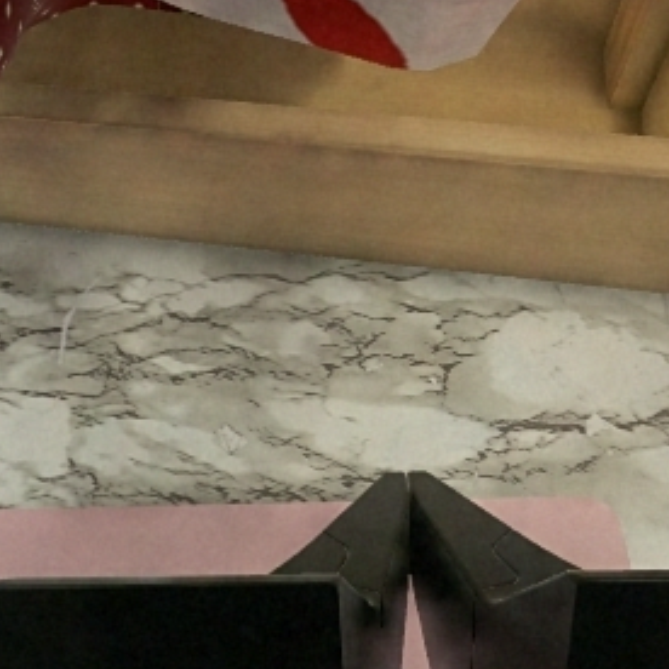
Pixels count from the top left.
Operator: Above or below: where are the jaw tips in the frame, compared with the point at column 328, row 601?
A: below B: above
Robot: B: above
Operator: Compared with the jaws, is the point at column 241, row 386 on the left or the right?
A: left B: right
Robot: A: left
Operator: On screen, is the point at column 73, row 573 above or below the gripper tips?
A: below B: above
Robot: A: below
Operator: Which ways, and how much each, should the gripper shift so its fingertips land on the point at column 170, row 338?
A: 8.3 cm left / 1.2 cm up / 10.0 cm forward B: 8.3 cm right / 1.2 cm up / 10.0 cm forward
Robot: A: 8.3 cm left / 1.2 cm up / 10.0 cm forward
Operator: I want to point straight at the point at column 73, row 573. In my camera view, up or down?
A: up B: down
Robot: B: down
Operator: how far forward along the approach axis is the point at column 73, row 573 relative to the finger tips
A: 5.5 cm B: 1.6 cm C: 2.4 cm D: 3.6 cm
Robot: D: 3.6 cm
